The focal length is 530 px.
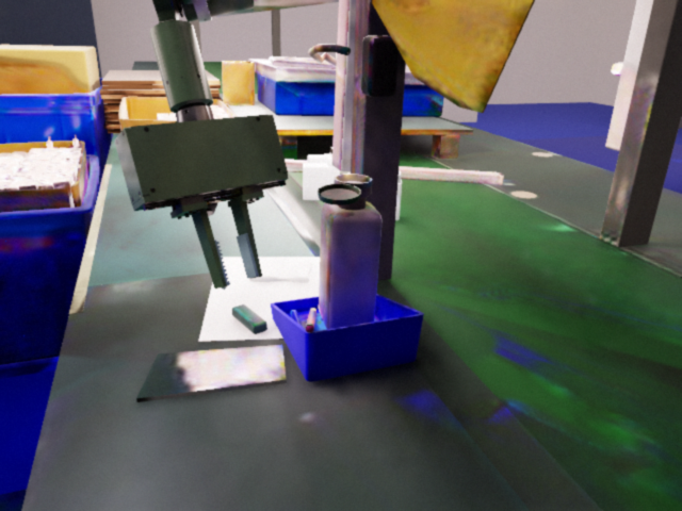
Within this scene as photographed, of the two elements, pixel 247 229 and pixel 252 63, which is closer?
pixel 247 229

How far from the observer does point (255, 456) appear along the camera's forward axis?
1.246 feet

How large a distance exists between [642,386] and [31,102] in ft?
4.767

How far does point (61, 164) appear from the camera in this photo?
1.162 m

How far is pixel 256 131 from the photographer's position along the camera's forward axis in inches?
21.74

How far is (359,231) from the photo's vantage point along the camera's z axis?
0.484 meters

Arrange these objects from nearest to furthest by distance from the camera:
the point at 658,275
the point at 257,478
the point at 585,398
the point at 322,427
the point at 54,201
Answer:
the point at 257,478, the point at 322,427, the point at 585,398, the point at 658,275, the point at 54,201

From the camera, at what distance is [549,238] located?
80.1 cm

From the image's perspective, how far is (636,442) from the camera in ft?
1.320

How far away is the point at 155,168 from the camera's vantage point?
48.9 cm

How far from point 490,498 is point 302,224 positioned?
545 mm

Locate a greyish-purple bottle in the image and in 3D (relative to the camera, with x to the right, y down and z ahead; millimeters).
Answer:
(352, 254), at (10, 0, 492)

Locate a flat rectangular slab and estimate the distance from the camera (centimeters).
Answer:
(179, 371), 46.5 centimeters

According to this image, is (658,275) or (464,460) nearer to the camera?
(464,460)

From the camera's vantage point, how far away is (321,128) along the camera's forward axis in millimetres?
1186

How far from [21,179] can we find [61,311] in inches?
11.03

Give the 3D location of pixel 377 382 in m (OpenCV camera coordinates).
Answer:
(0.032, 0.110, 0.463)

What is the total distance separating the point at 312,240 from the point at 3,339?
76.4cm

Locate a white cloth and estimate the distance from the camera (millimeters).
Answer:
(293, 267), 660 millimeters

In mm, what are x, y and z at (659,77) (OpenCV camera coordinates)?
(405, -227, 680)
